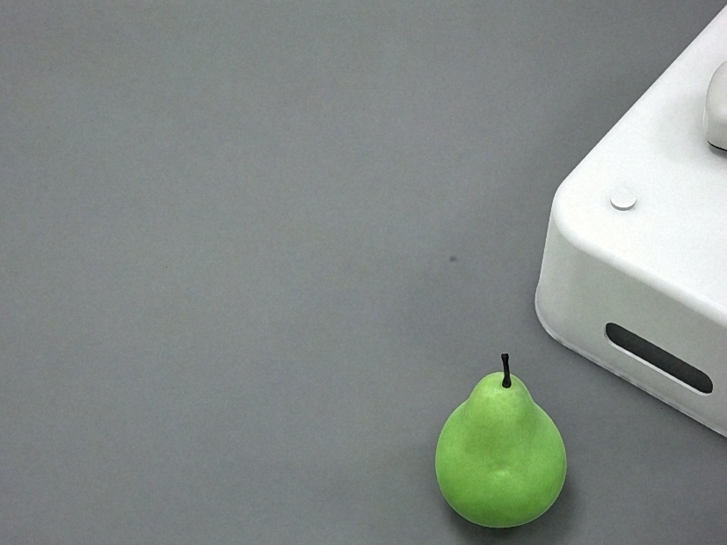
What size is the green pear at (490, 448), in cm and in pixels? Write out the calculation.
Actual size: about 7.2 cm
Edges: (461, 403), (536, 517)
Apparent size = sqrt((536 - 461)^2 + (517 - 403)^2) = 136 px
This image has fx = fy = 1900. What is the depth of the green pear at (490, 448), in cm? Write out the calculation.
Depth = focal length * actual size / apparent size = 1900 * 7.2 / 136 = 100.6 cm
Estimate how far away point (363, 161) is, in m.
1.210
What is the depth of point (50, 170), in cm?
122.3
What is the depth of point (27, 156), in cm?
123.2
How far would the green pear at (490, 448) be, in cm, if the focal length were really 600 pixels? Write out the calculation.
Depth = focal length * actual size / apparent size = 600 * 7.2 / 136 = 31.8 cm
